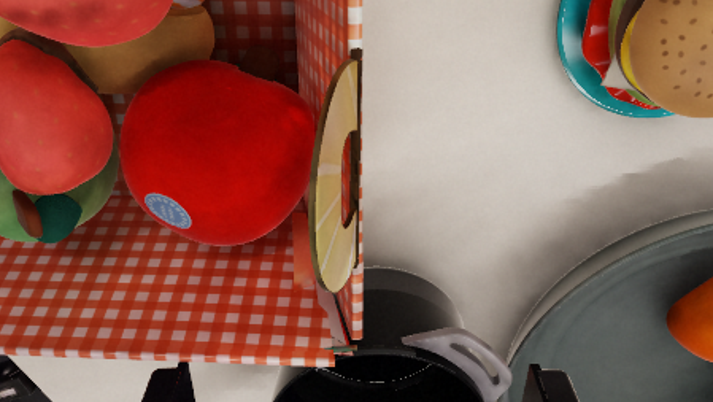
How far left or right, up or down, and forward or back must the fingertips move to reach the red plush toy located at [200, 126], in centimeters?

5.9 centimetres to the left, 1.2 centimetres up, 11.8 centimetres forward

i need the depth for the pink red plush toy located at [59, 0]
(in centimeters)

18.2 centimetres

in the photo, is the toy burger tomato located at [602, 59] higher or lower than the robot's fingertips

Higher

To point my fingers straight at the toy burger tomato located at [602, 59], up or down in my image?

Up

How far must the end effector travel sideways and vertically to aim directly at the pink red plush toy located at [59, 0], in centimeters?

8.9 centimetres to the left, 6.3 centimetres up

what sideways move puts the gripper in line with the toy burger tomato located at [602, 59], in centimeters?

11.0 centimetres to the right

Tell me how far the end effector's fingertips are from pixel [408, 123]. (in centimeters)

19.3 centimetres

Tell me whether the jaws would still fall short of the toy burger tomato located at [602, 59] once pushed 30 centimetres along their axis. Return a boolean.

False

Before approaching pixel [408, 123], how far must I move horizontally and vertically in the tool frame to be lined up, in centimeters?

2.8 centimetres to the right, 1.5 centimetres down

